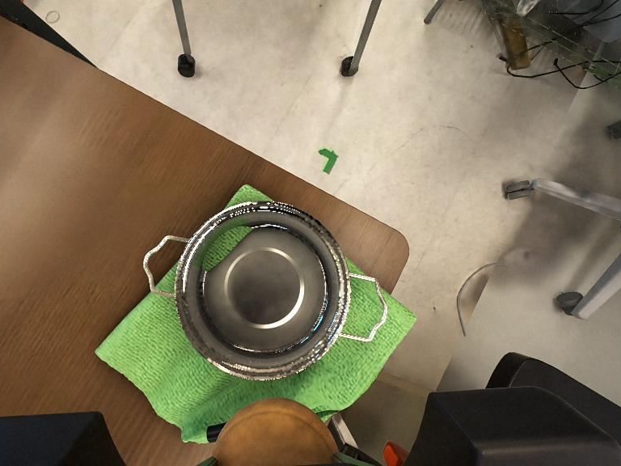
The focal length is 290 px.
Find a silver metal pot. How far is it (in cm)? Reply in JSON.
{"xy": [269, 273], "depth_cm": 19.5}
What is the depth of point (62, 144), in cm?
21.3
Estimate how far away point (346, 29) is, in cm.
100.6
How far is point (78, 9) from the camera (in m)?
0.964
